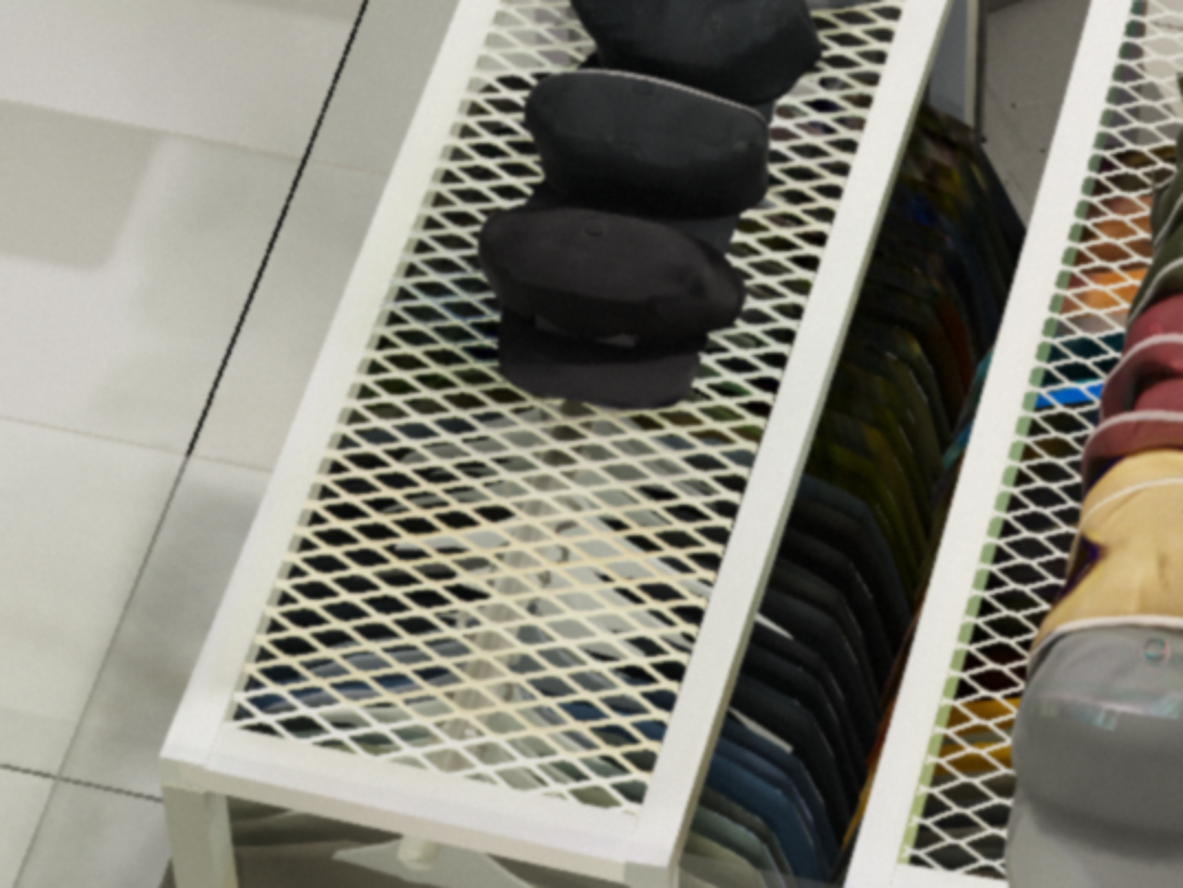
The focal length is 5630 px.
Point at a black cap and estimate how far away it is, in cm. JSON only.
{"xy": [569, 276], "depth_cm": 438.0}
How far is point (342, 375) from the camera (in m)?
4.44
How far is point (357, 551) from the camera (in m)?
4.63
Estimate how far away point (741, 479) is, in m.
4.63
